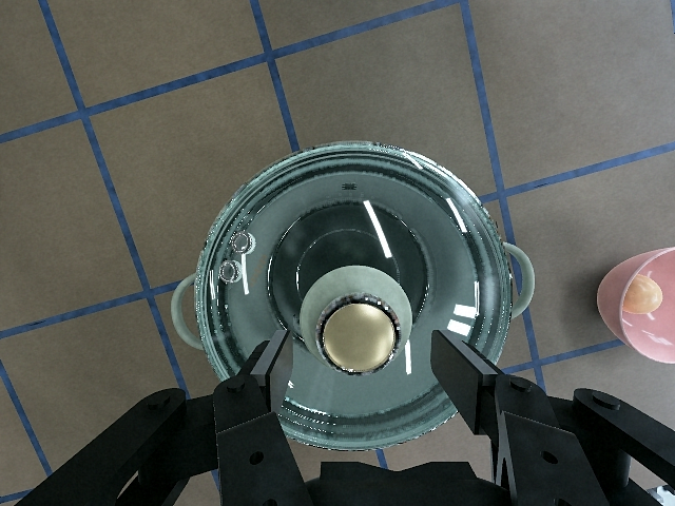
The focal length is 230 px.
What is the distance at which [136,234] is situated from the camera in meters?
0.311

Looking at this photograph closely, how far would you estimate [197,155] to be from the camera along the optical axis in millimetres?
300

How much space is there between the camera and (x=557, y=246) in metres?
0.310

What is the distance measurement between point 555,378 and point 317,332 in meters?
0.399

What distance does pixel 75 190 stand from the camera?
306 millimetres

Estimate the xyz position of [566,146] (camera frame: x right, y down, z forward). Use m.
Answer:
(0.290, -0.135, 0.297)

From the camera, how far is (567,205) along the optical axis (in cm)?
30.5

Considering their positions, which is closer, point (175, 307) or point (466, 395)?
point (466, 395)

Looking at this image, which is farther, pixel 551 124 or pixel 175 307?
pixel 551 124

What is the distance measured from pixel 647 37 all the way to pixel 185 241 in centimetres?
62.7

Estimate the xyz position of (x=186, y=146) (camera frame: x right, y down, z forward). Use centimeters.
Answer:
(-19.3, -13.6, 29.9)

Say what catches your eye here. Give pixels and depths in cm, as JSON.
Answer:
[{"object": "light green pot", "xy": [520, 306], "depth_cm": 20.0}]

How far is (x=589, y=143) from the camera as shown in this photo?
0.297 m

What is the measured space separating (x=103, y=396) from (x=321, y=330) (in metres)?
0.420

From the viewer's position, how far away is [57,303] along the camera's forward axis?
0.322 metres

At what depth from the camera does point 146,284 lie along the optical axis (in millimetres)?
318

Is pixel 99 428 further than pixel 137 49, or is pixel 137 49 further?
pixel 99 428

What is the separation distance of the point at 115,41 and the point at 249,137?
19.5 cm
